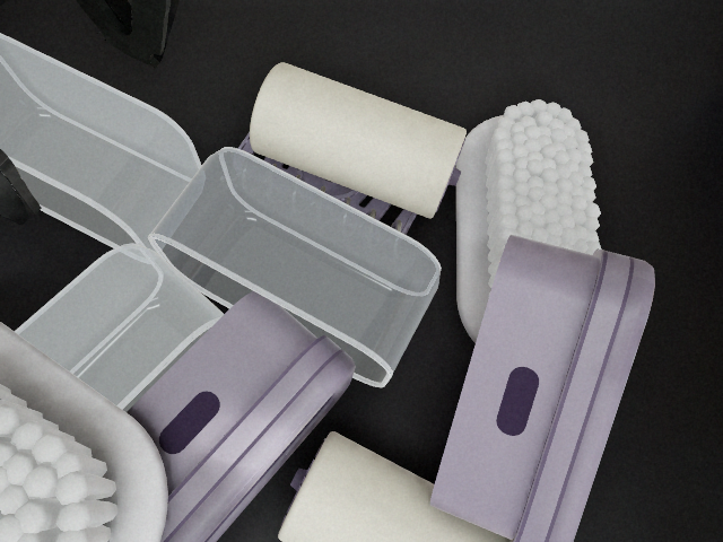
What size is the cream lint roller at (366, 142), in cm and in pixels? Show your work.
Physical span ≈ 6.6 cm
Opposite edges: (255, 101), (458, 177)
Span in pixels = √((458 − 255)² + (177 − 101)²) = 217 px
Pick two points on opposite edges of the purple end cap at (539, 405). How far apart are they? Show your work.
Physical span ≈ 6.7 cm
Opposite edges: (501, 536), (584, 253)
Span in pixels = √((584 − 501)² + (536 − 253)²) = 295 px
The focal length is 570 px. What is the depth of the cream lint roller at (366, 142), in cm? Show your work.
Distance = focal length × physical span / span in pixels = 570 × 6.6 / 217 = 17.3 cm
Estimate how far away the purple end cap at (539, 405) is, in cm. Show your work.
Distance = focal length × physical span / span in pixels = 570 × 6.7 / 295 = 12.9 cm
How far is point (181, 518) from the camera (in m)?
0.120
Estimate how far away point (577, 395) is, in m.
0.120
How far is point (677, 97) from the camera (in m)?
0.219
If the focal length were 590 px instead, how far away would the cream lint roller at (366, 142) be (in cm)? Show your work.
Distance = focal length × physical span / span in pixels = 590 × 6.6 / 217 = 17.9 cm
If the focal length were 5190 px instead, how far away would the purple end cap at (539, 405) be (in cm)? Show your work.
Distance = focal length × physical span / span in pixels = 5190 × 6.7 / 295 = 117.9 cm
